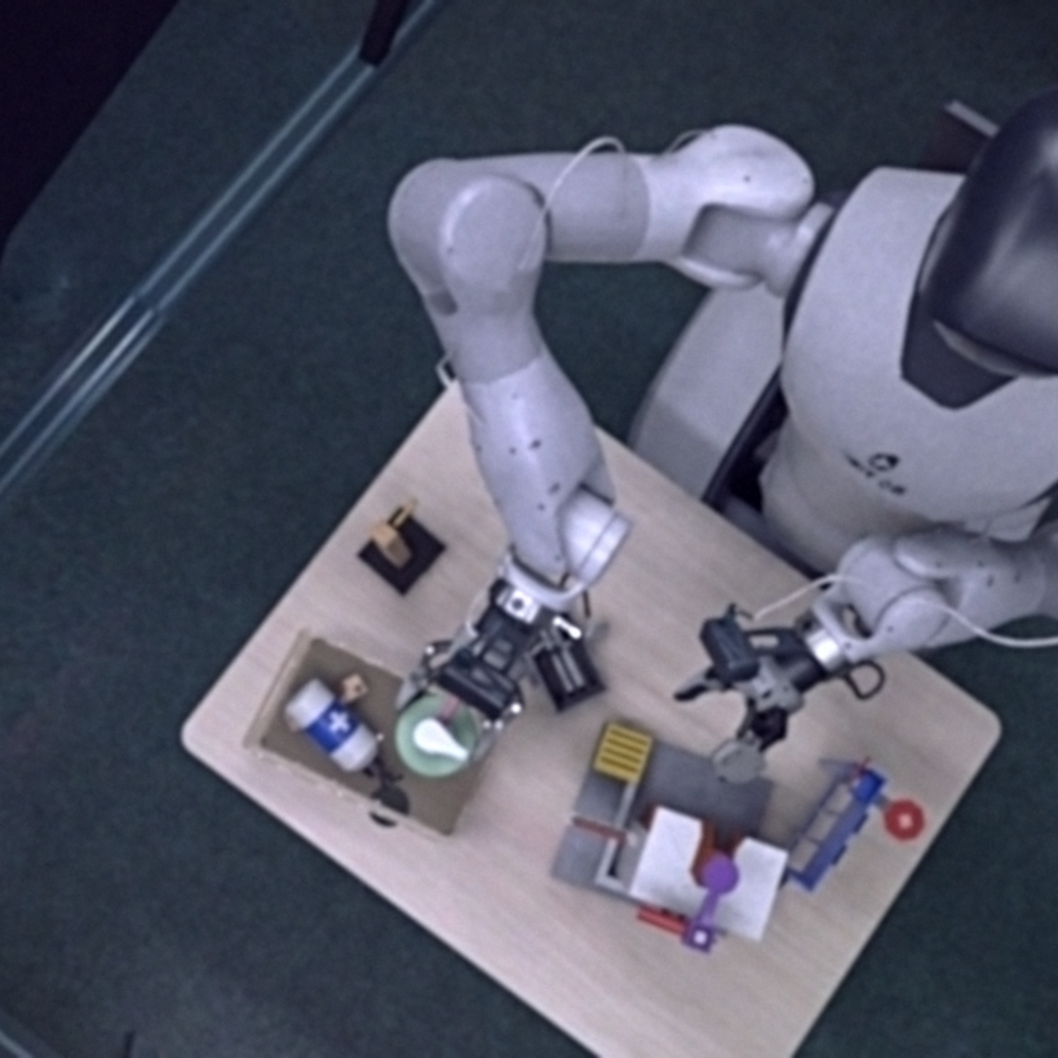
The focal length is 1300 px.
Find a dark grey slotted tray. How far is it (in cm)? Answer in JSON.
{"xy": [575, 641], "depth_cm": 154.3}
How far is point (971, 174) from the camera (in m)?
0.868
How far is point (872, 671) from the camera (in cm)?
158.8
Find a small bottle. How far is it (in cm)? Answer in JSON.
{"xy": [335, 739], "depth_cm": 147.0}
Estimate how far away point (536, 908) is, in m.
1.515
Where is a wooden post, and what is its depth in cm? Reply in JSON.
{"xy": [411, 544], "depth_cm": 156.4}
